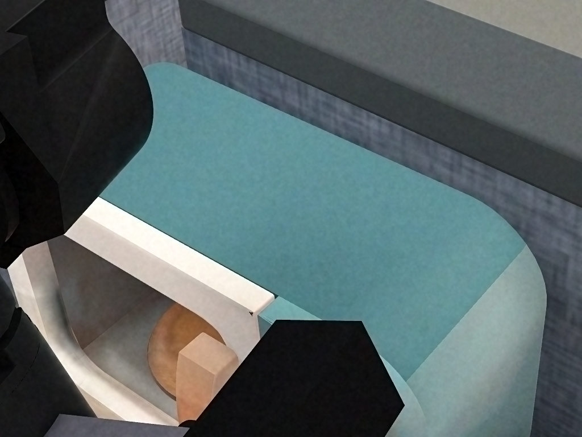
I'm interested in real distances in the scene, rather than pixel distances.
Q: So how far is pixel (223, 102) from pixel (312, 245)?
A: About 96 mm.
Q: Please tell me whether pixel (71, 176) or pixel (295, 174) is farther from the camera.
A: Pixel (295, 174).
Q: Work out how far pixel (312, 245) is from the camera's viewpoint.
A: About 402 mm.
Q: Who's farther from the camera here, pixel (206, 244) or pixel (223, 102)?
A: Pixel (223, 102).
Q: depth of pixel (78, 429)
A: About 262 mm.
